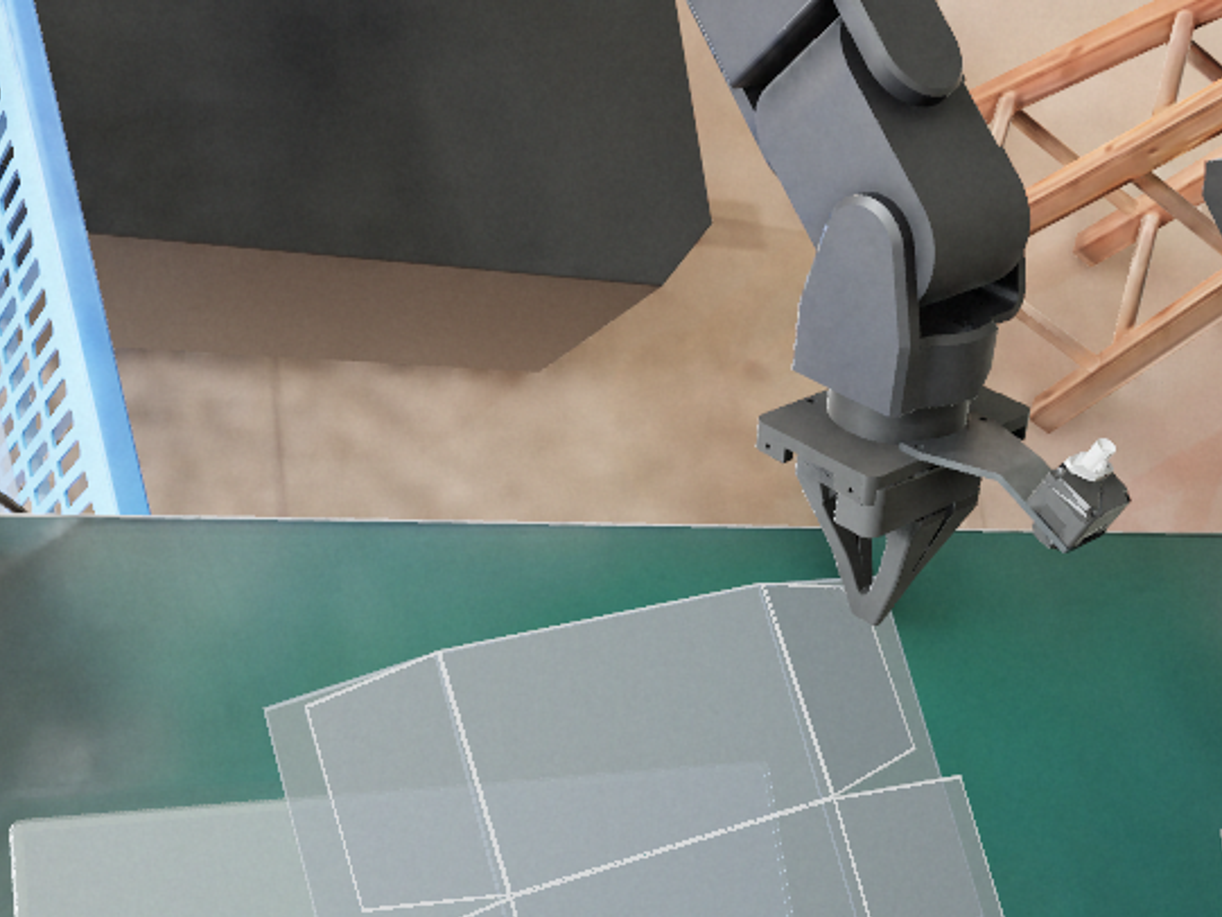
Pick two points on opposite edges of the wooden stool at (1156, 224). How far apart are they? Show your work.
Real span ≈ 33.6 cm
Edges: (1118, 18), (1179, 347)
Apparent span = √((1179 - 1118)² + (347 - 18)²) = 335 px
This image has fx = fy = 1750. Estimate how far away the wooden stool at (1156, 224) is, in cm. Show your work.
Distance from the camera = focal length · real span / apparent span = 1750 · 33.6 / 335 = 175.5 cm
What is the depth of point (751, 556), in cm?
75.9
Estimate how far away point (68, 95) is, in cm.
120.7
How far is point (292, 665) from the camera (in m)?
0.64
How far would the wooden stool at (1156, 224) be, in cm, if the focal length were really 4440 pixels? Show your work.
Distance from the camera = focal length · real span / apparent span = 4440 · 33.6 / 335 = 445.3 cm
